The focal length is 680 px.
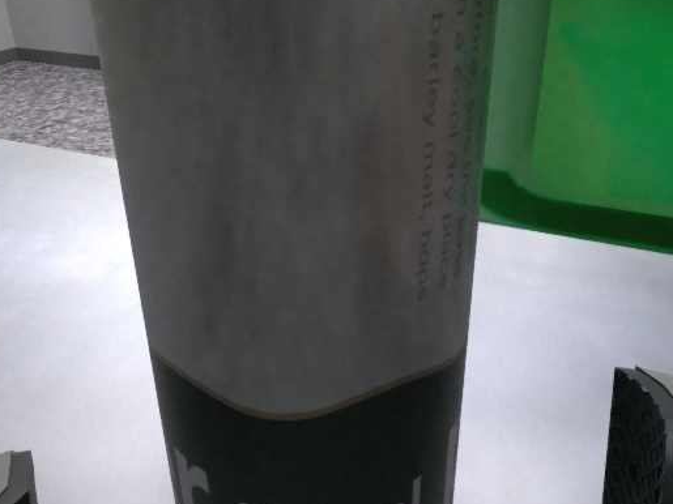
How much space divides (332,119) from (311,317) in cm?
2.7

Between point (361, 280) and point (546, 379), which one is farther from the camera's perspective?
point (546, 379)

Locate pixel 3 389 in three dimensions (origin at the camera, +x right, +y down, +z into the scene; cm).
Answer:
(-9.4, 3.9, 19.8)

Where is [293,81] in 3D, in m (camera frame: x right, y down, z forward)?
(-0.005, -0.019, 0.076)

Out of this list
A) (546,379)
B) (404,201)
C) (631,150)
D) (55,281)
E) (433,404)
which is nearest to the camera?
(404,201)

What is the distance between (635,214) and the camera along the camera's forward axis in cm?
51.9

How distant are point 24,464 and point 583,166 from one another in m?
0.491

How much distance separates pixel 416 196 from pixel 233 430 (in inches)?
1.78

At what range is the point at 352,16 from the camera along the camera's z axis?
0.073 metres

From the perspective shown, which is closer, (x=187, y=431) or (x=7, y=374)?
(x=187, y=431)

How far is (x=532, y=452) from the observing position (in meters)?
0.173

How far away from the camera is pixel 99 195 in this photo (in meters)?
0.317

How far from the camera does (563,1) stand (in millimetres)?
472

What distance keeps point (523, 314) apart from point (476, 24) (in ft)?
0.517

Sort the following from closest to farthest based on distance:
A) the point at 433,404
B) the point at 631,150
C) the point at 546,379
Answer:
the point at 433,404, the point at 546,379, the point at 631,150

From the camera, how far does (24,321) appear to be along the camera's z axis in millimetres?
228

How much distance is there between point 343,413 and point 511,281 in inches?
6.24

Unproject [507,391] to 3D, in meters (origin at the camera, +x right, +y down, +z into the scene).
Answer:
(0.049, 0.039, 0.193)

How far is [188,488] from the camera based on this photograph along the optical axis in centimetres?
11.9

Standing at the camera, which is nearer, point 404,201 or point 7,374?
point 404,201

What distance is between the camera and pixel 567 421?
182 millimetres

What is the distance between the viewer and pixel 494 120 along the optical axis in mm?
501

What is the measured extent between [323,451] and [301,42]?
0.060 metres
